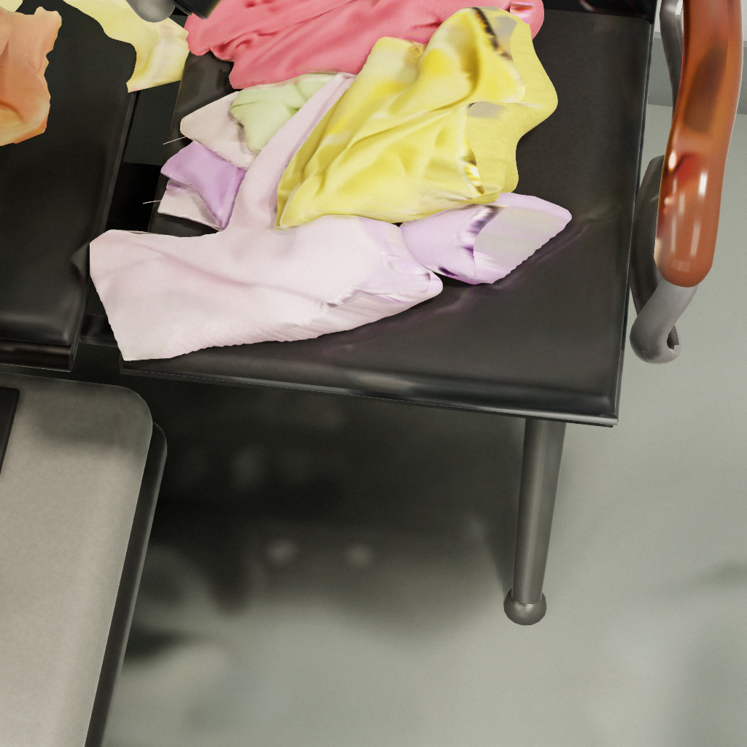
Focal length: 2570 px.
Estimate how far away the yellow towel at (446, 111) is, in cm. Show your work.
Real span ≈ 26.0 cm
Endpoints: (302, 145), (554, 87)
Span in the image = √((554 - 302)² + (145 - 87)²) = 259 px
Distance = focal length · real span / span in the image = 2570 · 26.0 / 259 = 258.0 cm
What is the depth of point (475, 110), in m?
2.44
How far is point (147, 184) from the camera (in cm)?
269.7
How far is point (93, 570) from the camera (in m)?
2.62
